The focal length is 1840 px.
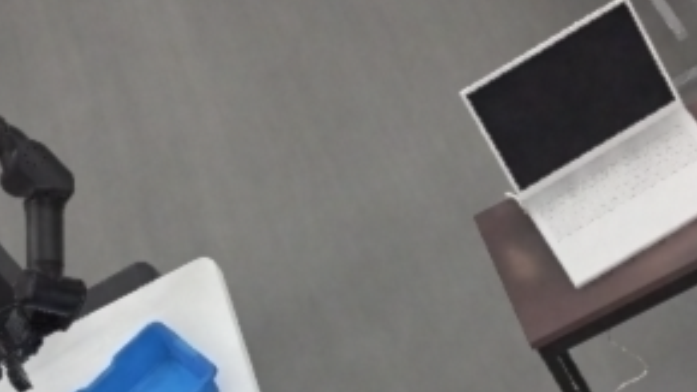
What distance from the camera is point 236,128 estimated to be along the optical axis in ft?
17.300

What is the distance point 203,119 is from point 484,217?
222.1cm

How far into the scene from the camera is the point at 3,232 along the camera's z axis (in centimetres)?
541.9

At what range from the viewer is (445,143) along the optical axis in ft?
15.959

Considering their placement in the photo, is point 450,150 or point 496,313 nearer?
point 496,313

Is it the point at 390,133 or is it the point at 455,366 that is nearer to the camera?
the point at 455,366

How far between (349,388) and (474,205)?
0.587 metres

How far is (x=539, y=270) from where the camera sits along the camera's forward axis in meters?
3.125

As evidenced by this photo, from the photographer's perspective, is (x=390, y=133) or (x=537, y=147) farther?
(x=390, y=133)

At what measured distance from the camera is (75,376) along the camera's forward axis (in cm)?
374.2

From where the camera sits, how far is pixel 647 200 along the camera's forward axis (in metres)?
3.107

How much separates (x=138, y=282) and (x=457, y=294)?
0.806 m

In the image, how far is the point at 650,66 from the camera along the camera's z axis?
3.184 m

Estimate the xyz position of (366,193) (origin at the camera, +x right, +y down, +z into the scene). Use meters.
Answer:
(0.048, -0.006, 4.868)

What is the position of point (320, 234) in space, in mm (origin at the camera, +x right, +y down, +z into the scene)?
(-72, 101, 4840)

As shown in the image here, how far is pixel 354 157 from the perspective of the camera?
4.980 meters

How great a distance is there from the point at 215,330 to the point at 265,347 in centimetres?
100.7

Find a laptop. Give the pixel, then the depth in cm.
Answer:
(602,152), 322.5 cm
